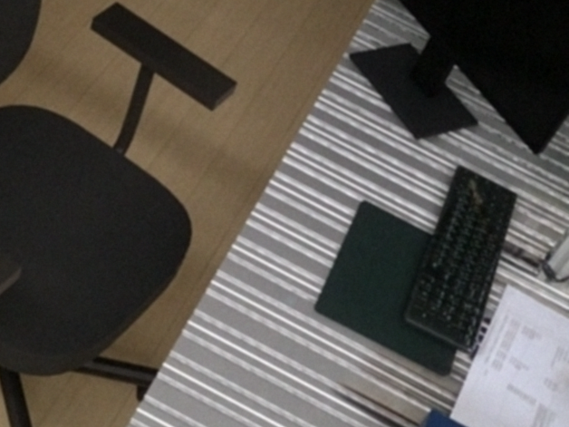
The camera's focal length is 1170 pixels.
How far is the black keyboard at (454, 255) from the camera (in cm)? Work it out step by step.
Real size ~ 11.0 cm
Edges: (428, 246), (496, 270)
Size in pixels = sqrt((496 - 428)**2 + (270 - 246)**2) = 72 px
Distance from the camera = focal length * real size / size in pixels = 1170 * 11.0 / 72 = 178.8 cm
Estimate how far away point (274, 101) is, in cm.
310.2
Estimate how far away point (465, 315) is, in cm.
169.0
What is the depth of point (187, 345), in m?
1.529
